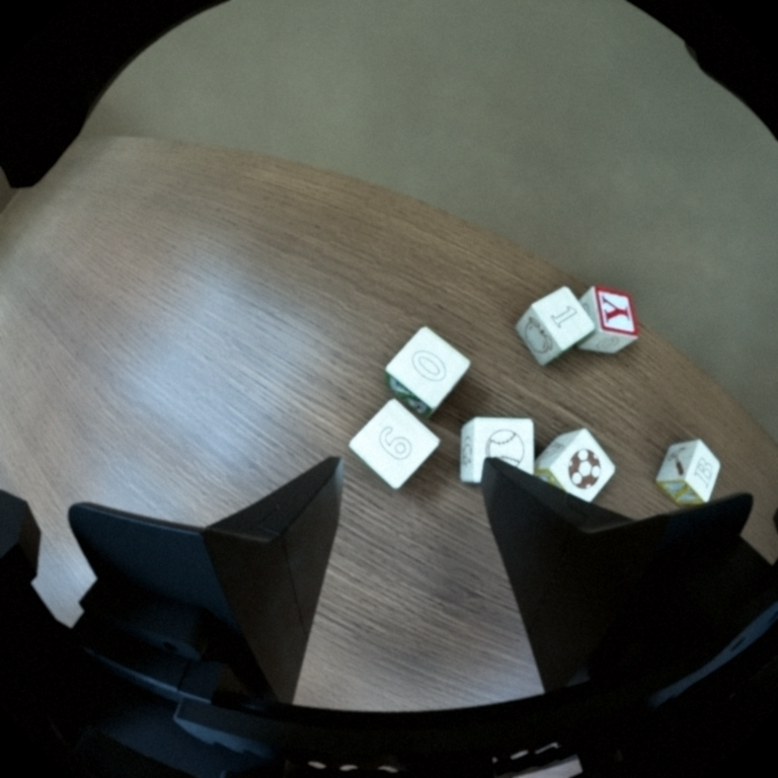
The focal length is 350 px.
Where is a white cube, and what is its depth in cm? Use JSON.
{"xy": [400, 450], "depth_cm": 15.1}
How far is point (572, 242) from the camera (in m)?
0.184
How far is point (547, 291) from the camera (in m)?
0.206
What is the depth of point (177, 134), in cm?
24.5
